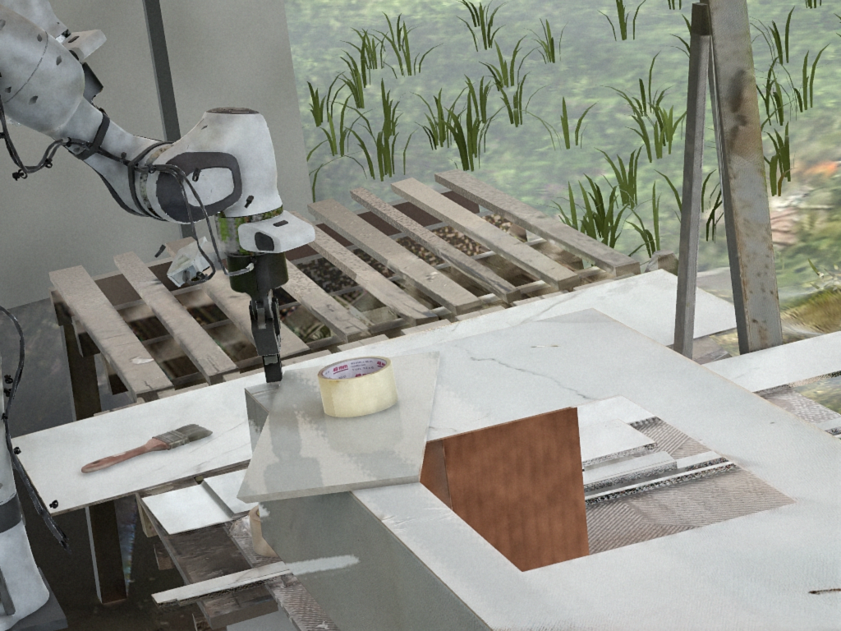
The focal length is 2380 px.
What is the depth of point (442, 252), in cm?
477.2
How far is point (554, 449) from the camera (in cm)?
298.5
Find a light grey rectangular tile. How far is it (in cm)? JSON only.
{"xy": [301, 428], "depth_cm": 282.9}
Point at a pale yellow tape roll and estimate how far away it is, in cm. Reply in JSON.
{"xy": [356, 393], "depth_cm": 283.4}
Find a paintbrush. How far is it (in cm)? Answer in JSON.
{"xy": [177, 436], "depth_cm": 391.2}
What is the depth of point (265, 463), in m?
2.716
